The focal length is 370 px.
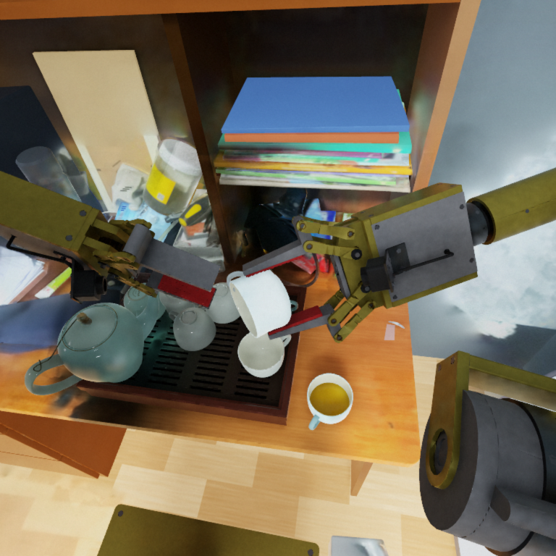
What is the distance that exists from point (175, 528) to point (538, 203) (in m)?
0.970

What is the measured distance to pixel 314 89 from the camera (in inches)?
22.05

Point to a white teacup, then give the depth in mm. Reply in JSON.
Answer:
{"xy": [263, 288], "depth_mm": 330}

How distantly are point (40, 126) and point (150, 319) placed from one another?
0.436m

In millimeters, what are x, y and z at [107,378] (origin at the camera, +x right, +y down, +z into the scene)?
(-229, 135, 494)

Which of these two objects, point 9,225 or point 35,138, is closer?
point 9,225

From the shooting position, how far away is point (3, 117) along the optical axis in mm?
612

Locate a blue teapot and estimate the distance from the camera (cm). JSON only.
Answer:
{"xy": [122, 346], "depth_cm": 48.3}

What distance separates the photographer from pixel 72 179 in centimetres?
75.6

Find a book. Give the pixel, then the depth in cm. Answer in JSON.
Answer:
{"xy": [406, 140], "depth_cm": 48.7}

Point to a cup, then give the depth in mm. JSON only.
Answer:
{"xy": [324, 391], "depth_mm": 533}

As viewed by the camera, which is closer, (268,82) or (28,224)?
(28,224)

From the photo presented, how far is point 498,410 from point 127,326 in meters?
0.442

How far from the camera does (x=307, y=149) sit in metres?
0.504

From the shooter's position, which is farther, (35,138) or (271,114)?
(35,138)

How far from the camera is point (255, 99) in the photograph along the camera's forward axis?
55.3cm

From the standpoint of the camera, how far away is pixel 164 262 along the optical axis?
0.976 ft

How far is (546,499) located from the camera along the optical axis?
16.1cm

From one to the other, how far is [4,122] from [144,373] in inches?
19.05

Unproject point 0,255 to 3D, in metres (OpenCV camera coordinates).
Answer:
(-0.592, -0.047, 0.783)

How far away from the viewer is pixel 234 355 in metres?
0.560
